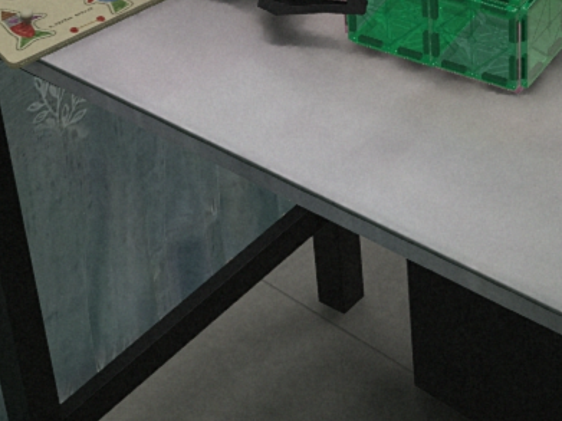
Which is farther from the spot the photo was taken from, the point at x=296, y=325 or the point at x=38, y=321? The point at x=296, y=325.
From where this photo was taken, how far away is the end tile located at x=535, y=56? Roughly 1.67 metres.
How far is the point at x=260, y=243 from me, looking through this camera? Roughly 2.43 metres.
Give me the direct distance from the point at x=523, y=345 to the end tile located at x=535, y=56. Roughly 0.63 metres.
how far is it the point at x=296, y=325 to the point at x=341, y=269 Roughly 0.09 metres.
What's the z-distance of the point at x=523, y=345 from the camera? Roughly 2.25 metres.
How far into the scene is the point at x=318, y=397, counting from the camera? Roughly 2.50 metres.
